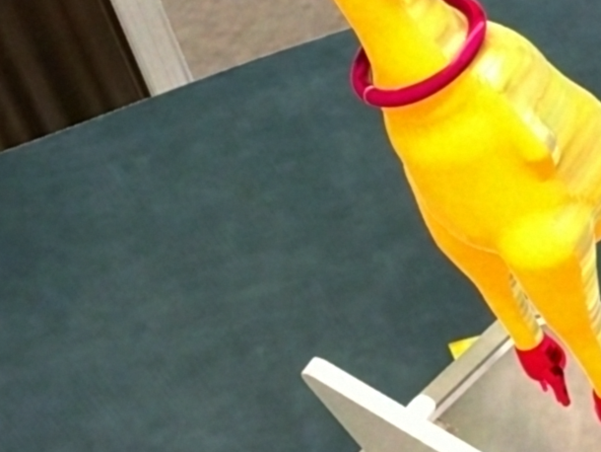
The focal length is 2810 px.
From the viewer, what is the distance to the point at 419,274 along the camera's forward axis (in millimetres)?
1418

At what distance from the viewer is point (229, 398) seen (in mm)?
1394

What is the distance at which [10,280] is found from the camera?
150.2cm

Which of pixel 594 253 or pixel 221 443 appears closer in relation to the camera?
pixel 594 253

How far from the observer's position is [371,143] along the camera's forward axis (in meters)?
1.497

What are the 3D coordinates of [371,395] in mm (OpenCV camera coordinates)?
(26, 62, 1028)

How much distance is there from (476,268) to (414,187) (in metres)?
0.047

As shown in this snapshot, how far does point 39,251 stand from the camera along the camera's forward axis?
1.512 meters

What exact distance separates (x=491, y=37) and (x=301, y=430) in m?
0.460

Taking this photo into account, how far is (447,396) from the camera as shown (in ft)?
3.716

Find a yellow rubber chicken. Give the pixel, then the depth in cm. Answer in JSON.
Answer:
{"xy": [463, 115], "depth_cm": 93.3}

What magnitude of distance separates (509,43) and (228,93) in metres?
0.628

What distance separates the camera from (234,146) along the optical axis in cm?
152.7

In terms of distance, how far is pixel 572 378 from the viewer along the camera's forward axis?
3.895 feet

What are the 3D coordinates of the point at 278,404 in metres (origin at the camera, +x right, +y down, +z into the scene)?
(-0.011, 0.087, 1.382)

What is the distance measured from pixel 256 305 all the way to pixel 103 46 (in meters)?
0.536
